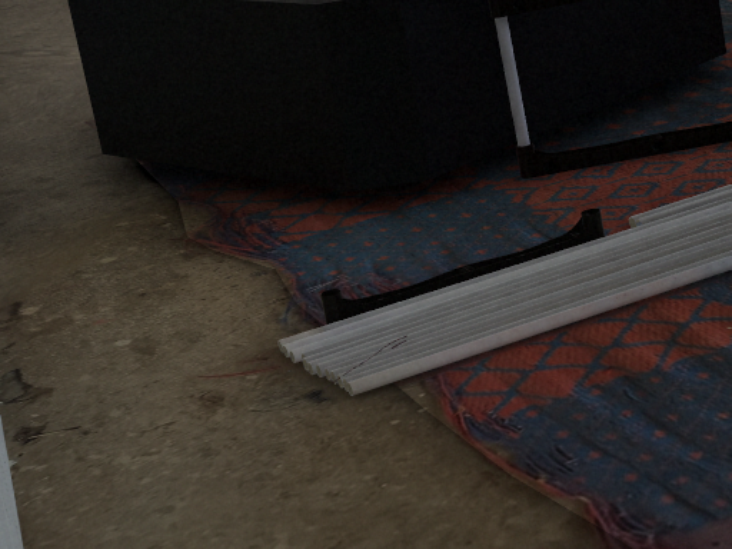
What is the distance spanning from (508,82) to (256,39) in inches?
11.05

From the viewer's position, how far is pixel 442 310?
2290 millimetres

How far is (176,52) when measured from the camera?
9.254ft

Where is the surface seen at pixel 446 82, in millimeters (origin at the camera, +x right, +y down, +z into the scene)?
(87, -207, 2641)

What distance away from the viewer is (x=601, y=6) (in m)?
2.778

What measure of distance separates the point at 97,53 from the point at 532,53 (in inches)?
21.96

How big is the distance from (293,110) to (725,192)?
50.2 centimetres

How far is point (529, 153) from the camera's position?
268.0cm

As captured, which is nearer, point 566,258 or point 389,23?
point 566,258

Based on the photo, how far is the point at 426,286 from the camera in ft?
7.702

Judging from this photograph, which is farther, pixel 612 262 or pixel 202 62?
pixel 202 62

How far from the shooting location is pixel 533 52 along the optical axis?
2719 mm

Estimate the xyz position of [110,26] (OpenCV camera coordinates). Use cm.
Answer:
(-30.3, -29.4, 290.8)

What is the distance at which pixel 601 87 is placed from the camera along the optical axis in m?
2.794

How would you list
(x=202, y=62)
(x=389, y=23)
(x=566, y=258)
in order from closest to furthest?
1. (x=566, y=258)
2. (x=389, y=23)
3. (x=202, y=62)

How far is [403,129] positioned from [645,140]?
0.884 ft

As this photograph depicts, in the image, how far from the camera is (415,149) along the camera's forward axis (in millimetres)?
2635
